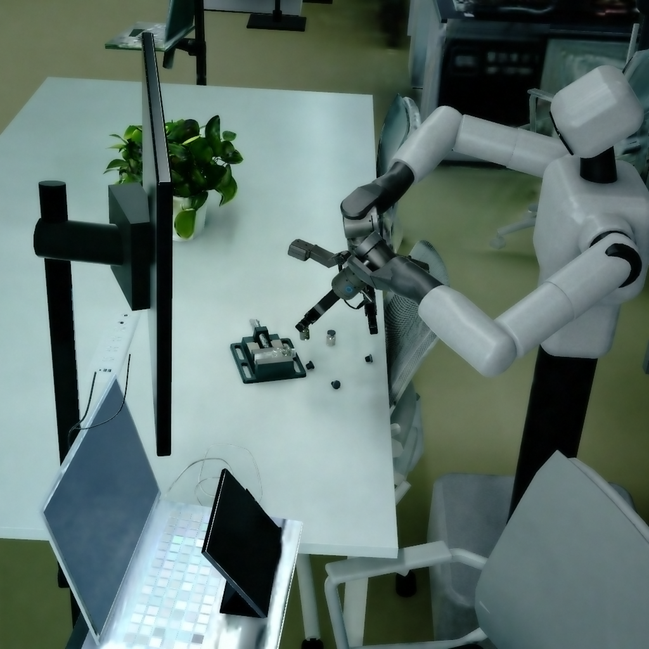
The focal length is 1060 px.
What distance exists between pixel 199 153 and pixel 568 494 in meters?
1.373

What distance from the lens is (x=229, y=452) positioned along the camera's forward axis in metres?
2.035

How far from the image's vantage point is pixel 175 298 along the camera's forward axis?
99.77 inches

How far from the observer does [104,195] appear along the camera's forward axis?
9.911 ft

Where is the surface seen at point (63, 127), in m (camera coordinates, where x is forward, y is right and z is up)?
(3.464, -0.849, 0.642)

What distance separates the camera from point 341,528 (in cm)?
186.7

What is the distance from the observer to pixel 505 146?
2.316 metres

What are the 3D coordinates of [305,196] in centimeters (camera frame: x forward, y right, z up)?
(308.6, -5.4, 37.0)

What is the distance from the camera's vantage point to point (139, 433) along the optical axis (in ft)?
6.803

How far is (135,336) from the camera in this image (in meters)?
2.380

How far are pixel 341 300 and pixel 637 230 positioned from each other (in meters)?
0.779

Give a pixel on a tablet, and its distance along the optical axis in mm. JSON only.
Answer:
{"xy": [237, 547], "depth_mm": 1549}

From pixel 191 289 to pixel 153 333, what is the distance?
1.382m

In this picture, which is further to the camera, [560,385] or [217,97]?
[217,97]

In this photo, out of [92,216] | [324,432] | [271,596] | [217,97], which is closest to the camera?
[271,596]

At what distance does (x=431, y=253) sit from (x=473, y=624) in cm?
86.1

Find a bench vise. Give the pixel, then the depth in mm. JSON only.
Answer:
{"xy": [275, 368], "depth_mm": 2241}

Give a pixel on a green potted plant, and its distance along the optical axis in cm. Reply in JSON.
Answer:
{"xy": [188, 170], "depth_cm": 278.6}

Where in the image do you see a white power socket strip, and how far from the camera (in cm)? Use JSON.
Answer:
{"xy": [119, 329], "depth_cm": 239.6}

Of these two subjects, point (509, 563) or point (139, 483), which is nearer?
point (139, 483)

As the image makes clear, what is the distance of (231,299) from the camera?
2545mm
